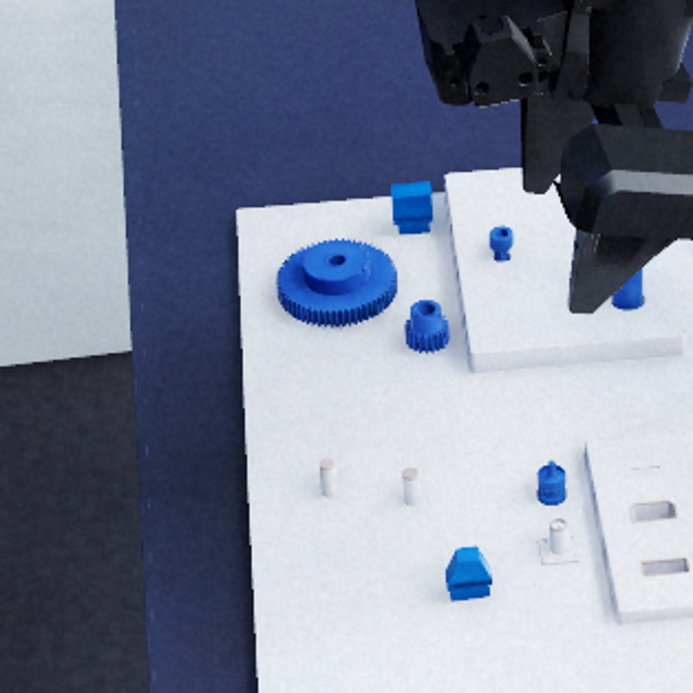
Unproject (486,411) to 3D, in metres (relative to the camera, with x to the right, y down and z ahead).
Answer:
(0.068, 0.031, 1.345)

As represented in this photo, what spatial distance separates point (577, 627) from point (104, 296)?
1.53 meters

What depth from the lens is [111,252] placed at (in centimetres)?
268.6

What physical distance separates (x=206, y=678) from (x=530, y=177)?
0.27m

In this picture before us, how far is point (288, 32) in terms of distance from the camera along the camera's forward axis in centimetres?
163.0

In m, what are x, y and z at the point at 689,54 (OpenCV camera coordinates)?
(0.195, -0.167, 1.585)

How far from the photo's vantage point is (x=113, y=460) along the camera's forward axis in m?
2.63

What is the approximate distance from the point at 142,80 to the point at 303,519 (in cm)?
39.6

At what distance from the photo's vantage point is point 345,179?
1512mm

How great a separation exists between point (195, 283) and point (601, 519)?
288mm

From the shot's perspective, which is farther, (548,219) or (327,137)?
(327,137)

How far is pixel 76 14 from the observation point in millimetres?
2547

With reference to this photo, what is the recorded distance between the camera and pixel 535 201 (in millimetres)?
1451

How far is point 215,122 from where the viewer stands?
1.56 meters

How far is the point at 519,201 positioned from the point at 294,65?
211 millimetres

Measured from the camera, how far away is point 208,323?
142.4 centimetres

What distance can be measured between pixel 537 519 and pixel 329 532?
0.10m

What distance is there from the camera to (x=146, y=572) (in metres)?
1.28

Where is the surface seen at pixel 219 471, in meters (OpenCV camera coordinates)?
(-0.061, 0.060, 1.335)
